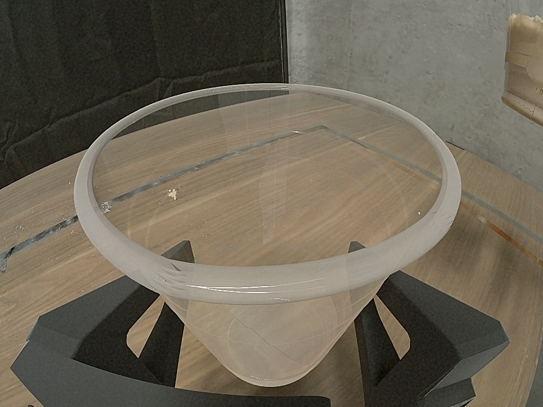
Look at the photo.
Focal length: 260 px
The Euclidean distance from the surface at (375, 401) to the clear plastic cup at (369, 174) measures 8.5 cm.
Out of the clear plastic cup at (369, 174) and the surface at (387, 326), closest to the camera is the clear plastic cup at (369, 174).
For the surface at (350, 9) versus the surface at (99, 278), the deeper object is the surface at (350, 9).
The surface at (375, 401) appears at a camera distance of 7.0 cm.
